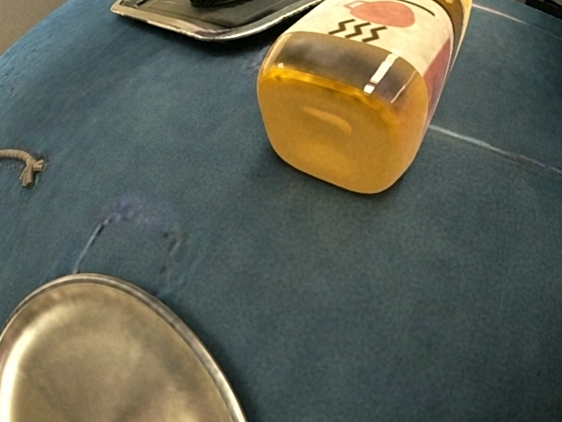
distance from camera to the black mesh holder seen at (x=214, y=1) (inches): 9.4
distance between the black mesh holder seen at (x=214, y=1) and the surface at (x=220, y=187) (inches): 8.0
the surface at (x=21, y=297) distance from viewpoint (inches): 4.9
which nearer the surface at (x=470, y=267) vs the surface at (x=159, y=166): surface at (x=470, y=267)
the surface at (x=27, y=34) depth (from camera) (inches): 16.1
